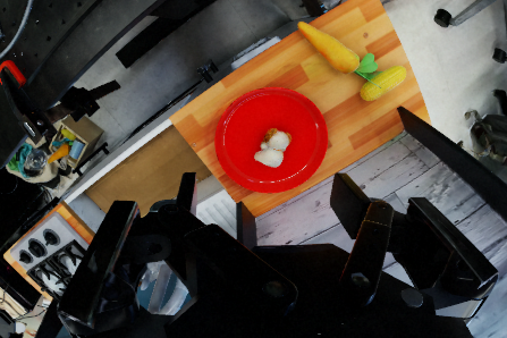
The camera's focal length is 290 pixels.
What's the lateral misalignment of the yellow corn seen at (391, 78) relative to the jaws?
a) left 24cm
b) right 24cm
b
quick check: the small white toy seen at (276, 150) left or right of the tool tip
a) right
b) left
a
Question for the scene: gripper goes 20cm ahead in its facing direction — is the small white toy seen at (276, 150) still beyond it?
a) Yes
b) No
a
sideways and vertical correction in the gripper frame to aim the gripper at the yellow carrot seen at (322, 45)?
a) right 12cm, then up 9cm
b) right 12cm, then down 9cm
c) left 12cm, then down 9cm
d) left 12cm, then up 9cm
a
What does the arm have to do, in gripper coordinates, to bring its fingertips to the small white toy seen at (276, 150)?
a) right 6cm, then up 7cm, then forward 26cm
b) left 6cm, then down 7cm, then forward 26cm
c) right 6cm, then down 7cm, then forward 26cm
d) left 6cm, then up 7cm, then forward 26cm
c
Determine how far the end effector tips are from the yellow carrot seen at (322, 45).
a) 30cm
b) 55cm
a
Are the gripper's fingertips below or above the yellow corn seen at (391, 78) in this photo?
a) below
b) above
a
